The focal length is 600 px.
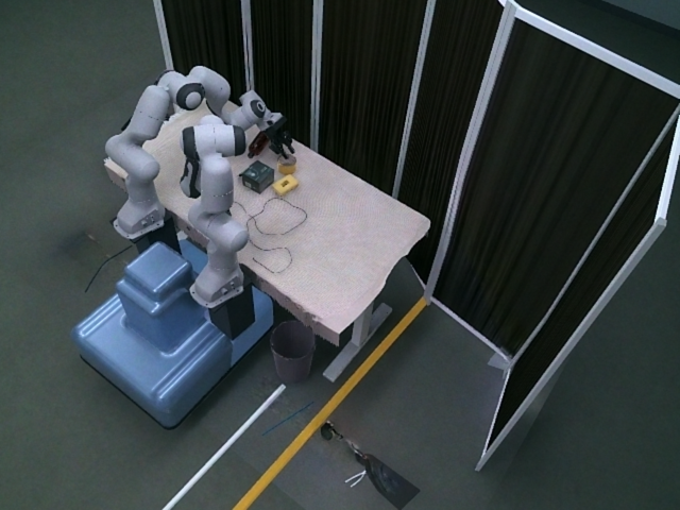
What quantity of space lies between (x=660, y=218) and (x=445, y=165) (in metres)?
1.31

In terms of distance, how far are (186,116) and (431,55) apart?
128.4 centimetres

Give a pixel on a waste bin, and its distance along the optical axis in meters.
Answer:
[295, 362], 2.729 meters

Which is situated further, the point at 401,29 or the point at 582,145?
the point at 401,29

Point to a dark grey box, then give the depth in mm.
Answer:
(260, 180), 2687 mm

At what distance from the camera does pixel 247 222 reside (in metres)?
2.61

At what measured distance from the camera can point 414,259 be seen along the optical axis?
325.6 centimetres

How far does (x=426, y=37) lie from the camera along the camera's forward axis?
2531 millimetres

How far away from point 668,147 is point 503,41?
660 mm

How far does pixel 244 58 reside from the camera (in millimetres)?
3216

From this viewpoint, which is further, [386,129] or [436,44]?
[386,129]

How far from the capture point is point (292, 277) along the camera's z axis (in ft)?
8.06

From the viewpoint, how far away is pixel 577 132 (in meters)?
2.01

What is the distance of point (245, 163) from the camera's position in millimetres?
2845

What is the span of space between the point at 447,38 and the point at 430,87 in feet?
0.88

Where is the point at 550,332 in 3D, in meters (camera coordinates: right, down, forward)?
(0.824, 0.301, 2.333)

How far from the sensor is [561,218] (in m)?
2.27

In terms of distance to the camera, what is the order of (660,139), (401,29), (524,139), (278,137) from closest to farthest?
(660,139) < (524,139) < (401,29) < (278,137)

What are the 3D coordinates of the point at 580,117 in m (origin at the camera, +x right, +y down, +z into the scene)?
(0.794, -0.454, 1.970)
